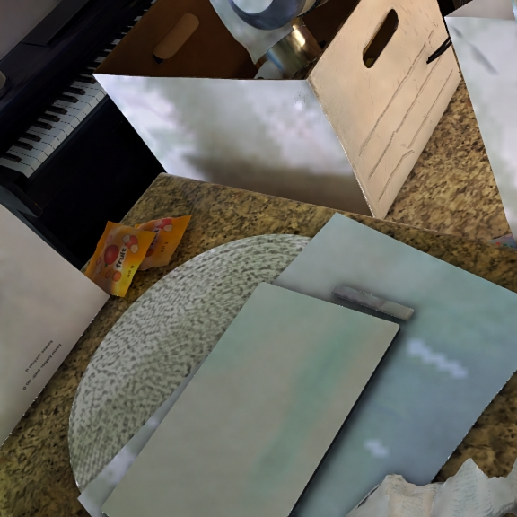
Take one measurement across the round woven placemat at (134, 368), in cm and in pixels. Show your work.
Actual size ≈ 32.3 cm
Edges: (68, 441), (254, 236)
Apparent size = sqrt((254 - 68)^2 + (441 - 236)^2) = 277 px
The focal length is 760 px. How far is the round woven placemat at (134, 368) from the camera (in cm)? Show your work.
Depth = focal length * actual size / apparent size = 760 * 32.3 / 277 = 88.6 cm
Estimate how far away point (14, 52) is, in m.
2.023
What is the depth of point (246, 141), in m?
1.038
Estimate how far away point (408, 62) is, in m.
1.051
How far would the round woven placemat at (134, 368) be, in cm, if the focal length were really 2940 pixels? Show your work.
Depth = focal length * actual size / apparent size = 2940 * 32.3 / 277 = 342.8 cm
